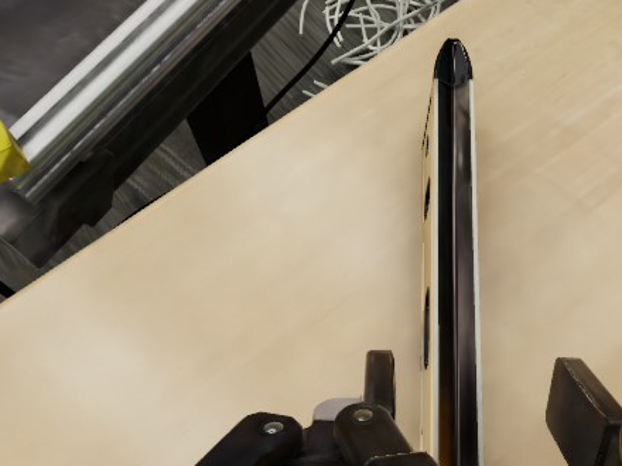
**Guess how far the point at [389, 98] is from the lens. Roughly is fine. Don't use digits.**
Twenty-nine centimetres

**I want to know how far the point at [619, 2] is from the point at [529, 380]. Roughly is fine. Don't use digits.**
Twenty-one centimetres

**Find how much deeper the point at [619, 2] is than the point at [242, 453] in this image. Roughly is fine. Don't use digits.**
Twenty-one centimetres

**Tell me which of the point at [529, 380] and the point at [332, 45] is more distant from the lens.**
The point at [332, 45]

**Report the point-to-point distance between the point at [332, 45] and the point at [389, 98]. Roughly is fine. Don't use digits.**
One hundred forty-two centimetres

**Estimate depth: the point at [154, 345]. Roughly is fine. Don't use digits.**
Twenty-three centimetres

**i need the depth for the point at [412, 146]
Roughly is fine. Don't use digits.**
Twenty-eight centimetres

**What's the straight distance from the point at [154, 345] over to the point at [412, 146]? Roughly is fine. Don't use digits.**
Fifteen centimetres

